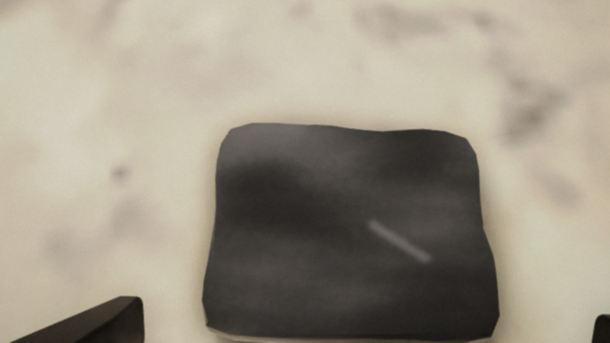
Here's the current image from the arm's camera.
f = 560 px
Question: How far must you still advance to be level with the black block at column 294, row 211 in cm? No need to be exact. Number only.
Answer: 4

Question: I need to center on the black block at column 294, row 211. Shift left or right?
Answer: left

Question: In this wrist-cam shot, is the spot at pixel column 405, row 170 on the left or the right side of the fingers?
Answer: right

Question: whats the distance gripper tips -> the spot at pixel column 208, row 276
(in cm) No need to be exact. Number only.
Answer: 5

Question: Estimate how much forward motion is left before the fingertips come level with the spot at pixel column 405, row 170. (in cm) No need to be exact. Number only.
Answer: 5

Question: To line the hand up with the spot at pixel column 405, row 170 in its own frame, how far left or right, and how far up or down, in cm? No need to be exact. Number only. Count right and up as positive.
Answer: 1, 2

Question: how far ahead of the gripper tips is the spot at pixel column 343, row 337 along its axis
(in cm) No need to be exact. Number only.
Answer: 2

